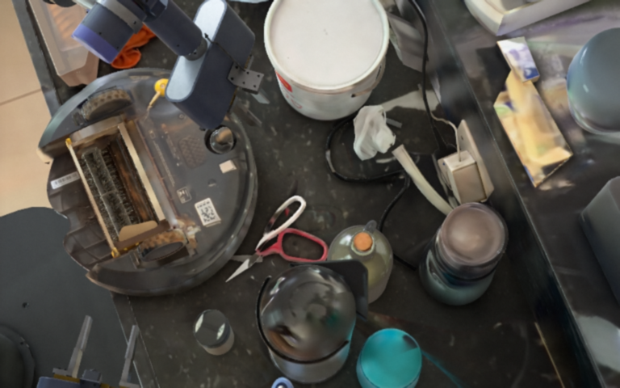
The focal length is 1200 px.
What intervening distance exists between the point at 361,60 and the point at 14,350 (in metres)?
0.941

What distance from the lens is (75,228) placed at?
186.7cm

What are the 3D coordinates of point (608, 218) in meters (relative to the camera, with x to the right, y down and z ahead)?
(0.379, 0.031, 1.531)

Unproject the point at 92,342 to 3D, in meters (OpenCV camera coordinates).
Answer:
(-0.423, 0.288, 2.343)

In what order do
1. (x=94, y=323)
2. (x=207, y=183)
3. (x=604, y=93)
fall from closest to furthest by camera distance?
(x=604, y=93) → (x=207, y=183) → (x=94, y=323)

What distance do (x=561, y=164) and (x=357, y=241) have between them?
302 millimetres

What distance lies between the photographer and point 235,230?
1806 millimetres

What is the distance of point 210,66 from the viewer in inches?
63.24

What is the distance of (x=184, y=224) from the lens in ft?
5.897

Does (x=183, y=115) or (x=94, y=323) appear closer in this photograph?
(x=183, y=115)

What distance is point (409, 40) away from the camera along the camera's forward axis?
184.9 centimetres

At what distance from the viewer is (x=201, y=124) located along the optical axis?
1640 millimetres

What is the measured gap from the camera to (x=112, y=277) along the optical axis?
5.870 feet

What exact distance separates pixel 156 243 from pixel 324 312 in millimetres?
349

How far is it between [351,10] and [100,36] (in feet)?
1.536

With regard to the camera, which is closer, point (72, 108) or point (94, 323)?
point (72, 108)

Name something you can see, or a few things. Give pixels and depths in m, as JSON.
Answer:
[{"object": "black cylindrical container", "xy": [450, 265], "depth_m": 1.675}, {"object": "power adapter", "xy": [472, 187], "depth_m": 1.778}, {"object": "white lidded bucket", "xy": [357, 97], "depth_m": 1.852}, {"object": "yellow rectangular packet", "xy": [540, 127], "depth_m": 1.674}]

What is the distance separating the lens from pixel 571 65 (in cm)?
159.7
